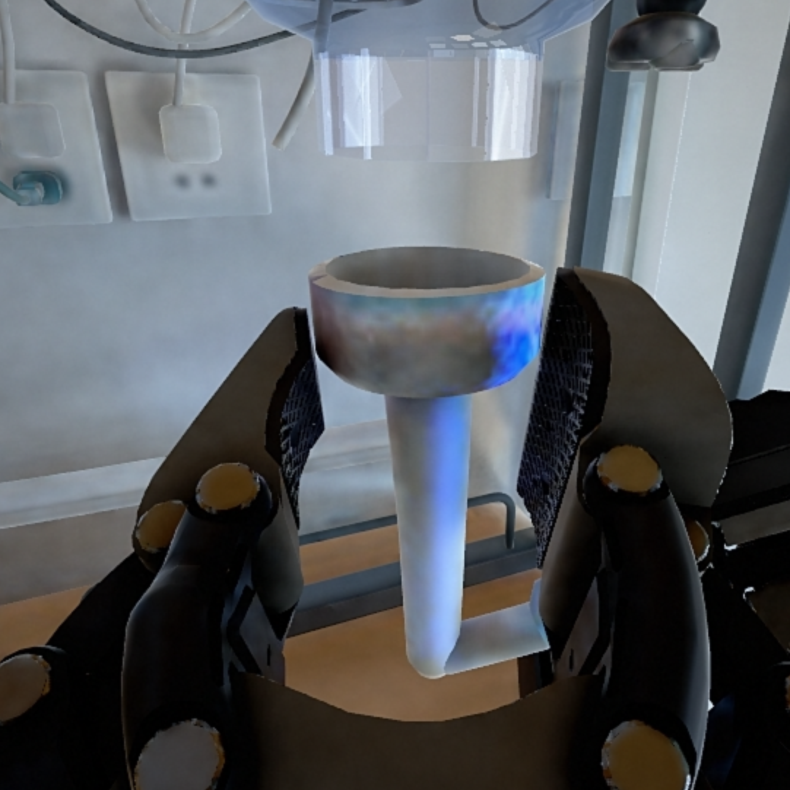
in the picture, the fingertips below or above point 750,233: below
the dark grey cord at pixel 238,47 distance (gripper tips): 0.28 metres
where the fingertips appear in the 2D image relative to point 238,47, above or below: below
